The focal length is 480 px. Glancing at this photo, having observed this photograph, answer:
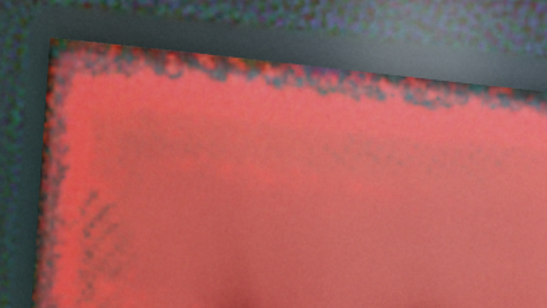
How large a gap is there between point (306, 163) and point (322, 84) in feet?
0.086

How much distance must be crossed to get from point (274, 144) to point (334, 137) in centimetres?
2.0

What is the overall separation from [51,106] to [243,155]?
0.064 m

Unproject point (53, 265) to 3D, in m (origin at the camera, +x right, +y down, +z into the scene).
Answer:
(-0.072, 0.037, 0.166)

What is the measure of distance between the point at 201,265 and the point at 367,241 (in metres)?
0.055

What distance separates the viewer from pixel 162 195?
16.2 centimetres

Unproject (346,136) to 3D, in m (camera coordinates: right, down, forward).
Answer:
(0.024, -0.006, 0.156)

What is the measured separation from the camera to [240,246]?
0.159 meters

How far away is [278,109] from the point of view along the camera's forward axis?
6.24 inches

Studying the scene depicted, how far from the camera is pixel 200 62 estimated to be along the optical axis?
0.162 m

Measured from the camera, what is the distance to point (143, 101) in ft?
0.538

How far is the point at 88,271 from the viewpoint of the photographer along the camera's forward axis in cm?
16.5

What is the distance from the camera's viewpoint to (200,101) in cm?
16.2

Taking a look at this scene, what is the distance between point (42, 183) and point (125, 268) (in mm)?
39

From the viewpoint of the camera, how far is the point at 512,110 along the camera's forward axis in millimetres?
149

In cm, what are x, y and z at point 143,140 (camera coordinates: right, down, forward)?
(-4.2, -0.4, 16.4)

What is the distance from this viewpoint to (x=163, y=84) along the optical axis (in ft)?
0.536
